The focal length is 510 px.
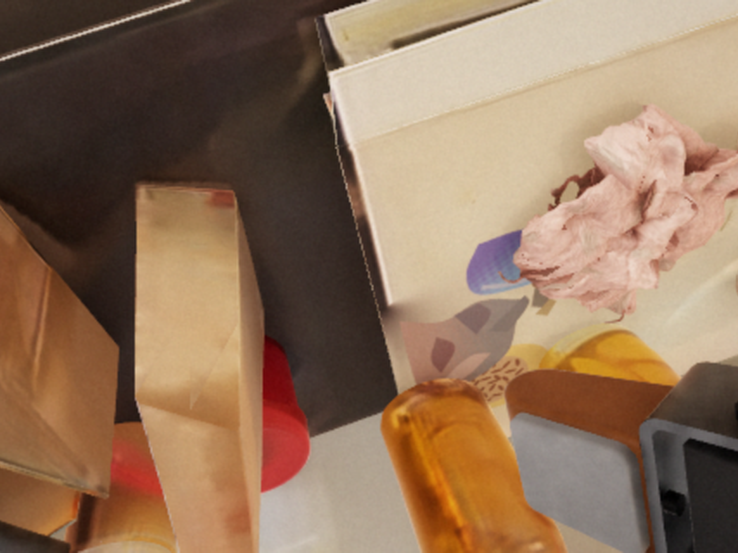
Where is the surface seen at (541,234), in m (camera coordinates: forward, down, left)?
(0.248, -0.020, -0.083)

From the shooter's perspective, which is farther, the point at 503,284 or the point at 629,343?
the point at 629,343

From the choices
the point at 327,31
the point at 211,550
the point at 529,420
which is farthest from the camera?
the point at 327,31

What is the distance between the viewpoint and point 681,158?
0.743ft

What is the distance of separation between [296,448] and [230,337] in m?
0.150

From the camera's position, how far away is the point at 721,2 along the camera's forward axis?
21.9 centimetres

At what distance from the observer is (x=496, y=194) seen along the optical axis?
24.8cm

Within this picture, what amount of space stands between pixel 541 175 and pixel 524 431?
175 mm

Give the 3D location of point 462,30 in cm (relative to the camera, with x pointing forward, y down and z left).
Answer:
(20.4, -9.8, -3.7)

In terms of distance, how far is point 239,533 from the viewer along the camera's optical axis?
0.678 feet

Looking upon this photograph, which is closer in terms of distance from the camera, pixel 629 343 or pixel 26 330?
pixel 26 330

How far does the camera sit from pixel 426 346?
0.310 meters

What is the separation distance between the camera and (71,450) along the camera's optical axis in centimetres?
20.8

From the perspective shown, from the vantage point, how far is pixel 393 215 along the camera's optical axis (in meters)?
0.239

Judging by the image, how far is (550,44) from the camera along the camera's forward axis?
212 mm

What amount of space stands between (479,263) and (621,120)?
0.094 m

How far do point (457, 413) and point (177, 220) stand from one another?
0.192 metres
